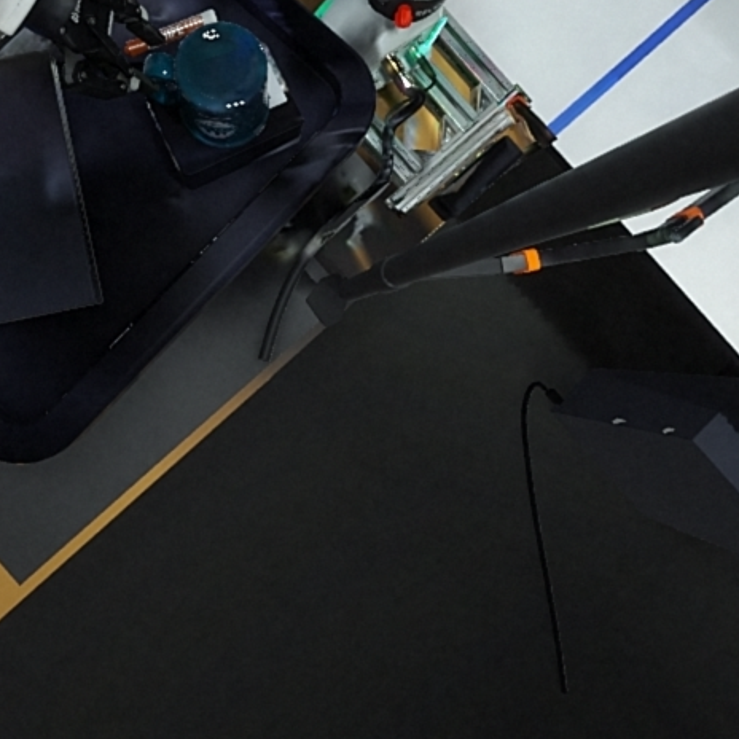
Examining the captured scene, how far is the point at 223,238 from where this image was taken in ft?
2.204

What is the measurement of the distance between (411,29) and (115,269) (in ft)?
1.771

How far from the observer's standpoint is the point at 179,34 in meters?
0.669

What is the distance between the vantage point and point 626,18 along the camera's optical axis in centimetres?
108.4

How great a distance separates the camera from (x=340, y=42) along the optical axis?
0.704 meters

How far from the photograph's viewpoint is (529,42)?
104.0cm

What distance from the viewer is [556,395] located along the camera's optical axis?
1.897 meters

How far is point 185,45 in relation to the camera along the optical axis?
54.3 cm

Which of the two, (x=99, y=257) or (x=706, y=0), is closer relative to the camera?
(x=99, y=257)

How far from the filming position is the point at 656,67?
1.102 metres

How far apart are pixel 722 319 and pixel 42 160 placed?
43.58 inches

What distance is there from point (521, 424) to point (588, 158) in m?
0.966

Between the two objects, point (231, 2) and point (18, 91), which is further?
point (231, 2)

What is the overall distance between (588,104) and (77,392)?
37.59 inches

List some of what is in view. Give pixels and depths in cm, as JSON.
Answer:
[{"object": "mug", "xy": [207, 67], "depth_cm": 55.0}]

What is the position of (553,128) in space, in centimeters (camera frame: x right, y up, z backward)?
(29.6, 41.6, -105.7)

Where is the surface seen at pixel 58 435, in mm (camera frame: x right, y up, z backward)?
(-358, -76, -631)

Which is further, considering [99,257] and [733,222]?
[733,222]
